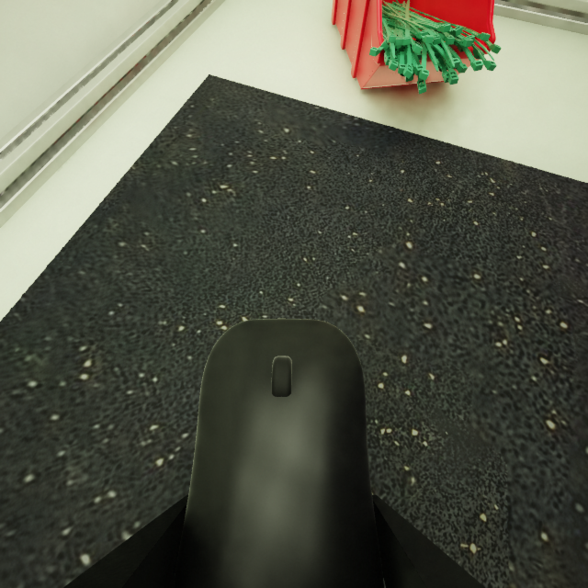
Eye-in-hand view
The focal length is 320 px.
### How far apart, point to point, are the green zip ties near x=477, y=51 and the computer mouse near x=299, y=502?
In the real scene, the green zip ties near x=477, y=51 and the computer mouse near x=299, y=502 are separated by 45.5 cm, point to point.

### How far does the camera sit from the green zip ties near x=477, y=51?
The green zip ties near x=477, y=51 has a depth from the camera of 34.3 cm.

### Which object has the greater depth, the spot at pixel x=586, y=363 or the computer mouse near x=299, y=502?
In terms of distance to the camera, between the spot at pixel x=586, y=363 and the computer mouse near x=299, y=502 the larger belongs to the spot at pixel x=586, y=363.

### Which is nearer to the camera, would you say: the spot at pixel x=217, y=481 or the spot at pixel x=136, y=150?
Looking at the spot at pixel x=217, y=481 and the spot at pixel x=136, y=150, the camera sits closer to the spot at pixel x=217, y=481.

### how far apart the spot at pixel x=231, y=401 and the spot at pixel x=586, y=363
The segment joining the spot at pixel x=231, y=401 and the spot at pixel x=586, y=363 has a length of 33.3 cm.

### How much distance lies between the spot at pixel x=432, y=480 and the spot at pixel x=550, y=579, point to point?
distance from the spot at pixel x=432, y=480 to the spot at pixel x=550, y=579 is roughly 9.3 cm

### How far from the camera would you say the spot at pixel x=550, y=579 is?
The camera sees the spot at pixel x=550, y=579 at a depth of 21.9 cm.

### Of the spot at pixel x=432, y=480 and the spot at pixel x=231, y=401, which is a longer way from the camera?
Between the spot at pixel x=231, y=401 and the spot at pixel x=432, y=480, the one that lies farther from the camera is the spot at pixel x=432, y=480.

